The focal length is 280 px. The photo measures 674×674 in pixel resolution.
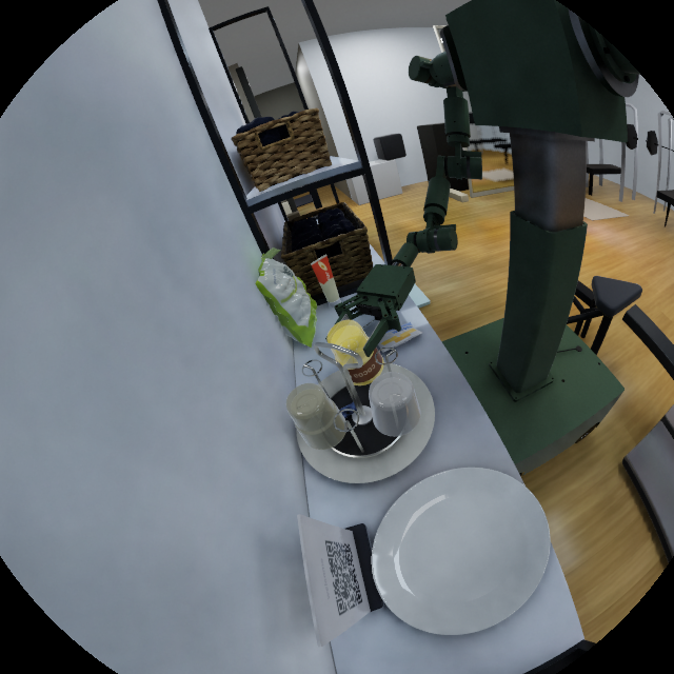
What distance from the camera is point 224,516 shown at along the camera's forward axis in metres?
0.22

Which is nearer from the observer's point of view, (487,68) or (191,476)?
(191,476)

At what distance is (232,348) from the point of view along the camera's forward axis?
1.277 ft

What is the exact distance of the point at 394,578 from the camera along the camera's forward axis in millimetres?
295

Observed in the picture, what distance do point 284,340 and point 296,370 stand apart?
0.08 m

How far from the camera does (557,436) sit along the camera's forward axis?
594mm

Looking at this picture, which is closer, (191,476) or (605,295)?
(191,476)

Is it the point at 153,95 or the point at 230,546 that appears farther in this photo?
the point at 153,95

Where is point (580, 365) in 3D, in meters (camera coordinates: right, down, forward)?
(0.863, 0.103, 0.709)

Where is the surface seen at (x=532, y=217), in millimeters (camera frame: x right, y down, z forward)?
(409, -250, 442)

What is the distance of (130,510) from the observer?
0.12 meters

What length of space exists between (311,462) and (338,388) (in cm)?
18.3

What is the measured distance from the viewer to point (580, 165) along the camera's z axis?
313 millimetres

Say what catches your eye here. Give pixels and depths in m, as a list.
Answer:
- white plate [445, 582]: 0.269 m
- metal cup rack [362, 433]: 0.494 m
- wicker basket [293, 162]: 0.680 m
- sign stand [351, 596]: 0.241 m
- clear cup [398, 408]: 0.374 m
- translucent beige cup [320, 427]: 0.427 m

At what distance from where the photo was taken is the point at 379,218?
0.75m

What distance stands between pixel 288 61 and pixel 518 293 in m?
1.67

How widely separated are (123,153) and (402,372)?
605 millimetres

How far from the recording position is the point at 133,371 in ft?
0.59
